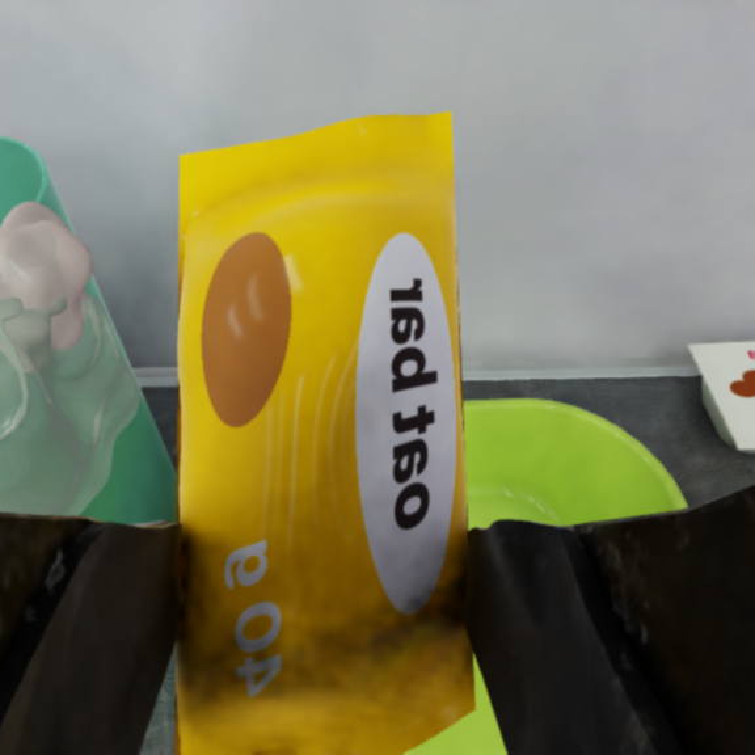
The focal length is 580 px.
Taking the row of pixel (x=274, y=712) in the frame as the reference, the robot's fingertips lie above it.
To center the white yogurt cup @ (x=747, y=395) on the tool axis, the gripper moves 31.6 cm right and 13.6 cm down.
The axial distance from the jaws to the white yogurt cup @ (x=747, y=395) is 29.0 cm.
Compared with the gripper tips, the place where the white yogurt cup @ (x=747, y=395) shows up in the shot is higher.
